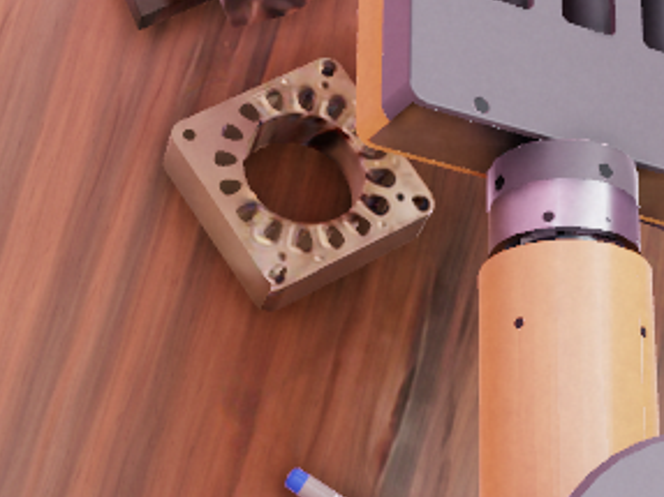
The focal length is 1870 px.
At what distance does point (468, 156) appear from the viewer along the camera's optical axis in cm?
55.7

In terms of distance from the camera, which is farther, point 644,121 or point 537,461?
point 644,121

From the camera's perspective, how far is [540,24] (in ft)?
1.831

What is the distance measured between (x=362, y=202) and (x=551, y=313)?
7.15 inches

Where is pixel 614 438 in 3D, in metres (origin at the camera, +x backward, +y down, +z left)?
(-0.503, 0.051, -0.076)

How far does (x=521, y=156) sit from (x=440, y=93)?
1.33 inches

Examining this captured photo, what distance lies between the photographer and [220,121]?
0.691 m

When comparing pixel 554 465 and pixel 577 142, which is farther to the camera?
pixel 577 142

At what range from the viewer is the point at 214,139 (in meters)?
0.687

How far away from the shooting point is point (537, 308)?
520mm

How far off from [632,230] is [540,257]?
0.111 ft

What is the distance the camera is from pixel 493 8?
55.2cm

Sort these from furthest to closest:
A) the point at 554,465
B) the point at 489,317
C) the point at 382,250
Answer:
1. the point at 382,250
2. the point at 489,317
3. the point at 554,465

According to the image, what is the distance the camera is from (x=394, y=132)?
545 mm

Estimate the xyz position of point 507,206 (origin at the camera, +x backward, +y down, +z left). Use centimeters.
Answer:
(-54.4, -1.2, -5.1)

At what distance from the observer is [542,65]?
0.553 meters

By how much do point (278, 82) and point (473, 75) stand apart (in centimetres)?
17.7
